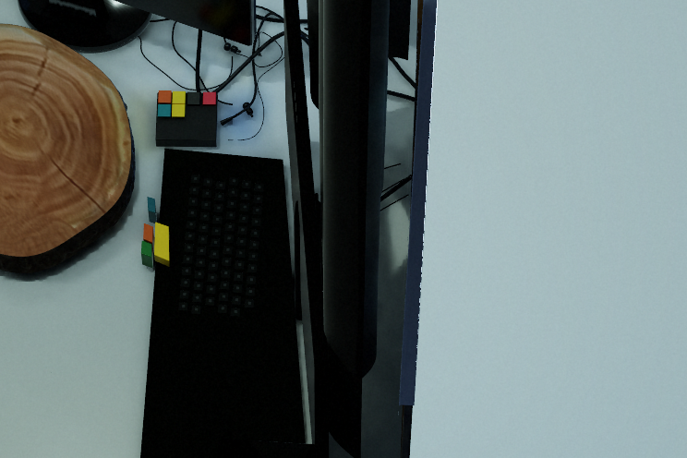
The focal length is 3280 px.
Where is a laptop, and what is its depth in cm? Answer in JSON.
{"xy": [208, 204], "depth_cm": 469.7}
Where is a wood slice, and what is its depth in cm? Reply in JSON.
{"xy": [21, 182], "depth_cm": 467.3}
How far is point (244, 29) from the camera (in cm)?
469.5
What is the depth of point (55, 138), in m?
4.71
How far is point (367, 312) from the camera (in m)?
4.28
